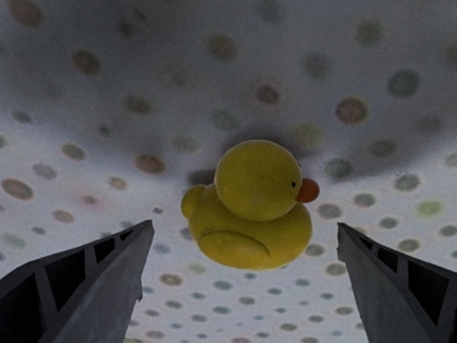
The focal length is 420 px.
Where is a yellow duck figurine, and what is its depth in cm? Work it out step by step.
Pixel: (253, 186)
Opposite edges: (208, 257), (300, 167)
Size in pixels = sqrt((300 - 208)^2 + (257 - 167)^2) = 129 px
Physical size ≈ 3.5 cm
Distance from the camera = focal length * physical size / size in pixels = 420 * 3.5 / 129 = 11.4 cm
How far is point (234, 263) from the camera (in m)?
0.112
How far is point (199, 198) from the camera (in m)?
0.122
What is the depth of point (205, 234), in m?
0.113
